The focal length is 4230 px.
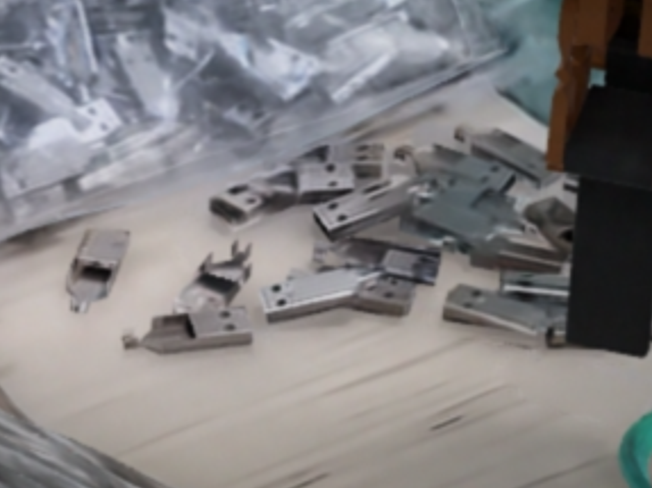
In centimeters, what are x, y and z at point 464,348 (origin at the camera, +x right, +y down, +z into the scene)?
(3.8, 2.8, 115.0)

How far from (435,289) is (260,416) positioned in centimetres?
7.7

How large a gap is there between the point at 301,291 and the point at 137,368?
0.171ft

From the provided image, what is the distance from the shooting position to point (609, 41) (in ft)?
3.35

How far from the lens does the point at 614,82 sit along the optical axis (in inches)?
41.95

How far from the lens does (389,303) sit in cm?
115.5

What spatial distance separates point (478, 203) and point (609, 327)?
124 millimetres

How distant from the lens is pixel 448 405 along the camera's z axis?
44.43 inches

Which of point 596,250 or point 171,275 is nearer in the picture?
point 596,250

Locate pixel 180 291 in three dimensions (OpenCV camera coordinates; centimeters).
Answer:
(-4.0, 1.3, 116.5)

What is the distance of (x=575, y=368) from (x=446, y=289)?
0.159ft

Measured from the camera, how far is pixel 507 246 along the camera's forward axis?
3.870ft

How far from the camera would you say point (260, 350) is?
3.754 ft

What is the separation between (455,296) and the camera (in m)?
1.16

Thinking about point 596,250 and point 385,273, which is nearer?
point 596,250

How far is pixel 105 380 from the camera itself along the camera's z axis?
3.708ft

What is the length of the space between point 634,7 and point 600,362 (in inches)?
6.30

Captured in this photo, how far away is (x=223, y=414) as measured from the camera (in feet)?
3.68

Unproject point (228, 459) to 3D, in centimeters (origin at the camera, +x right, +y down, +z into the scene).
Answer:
(-2.6, 5.6, 110.5)

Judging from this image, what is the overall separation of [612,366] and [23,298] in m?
0.16
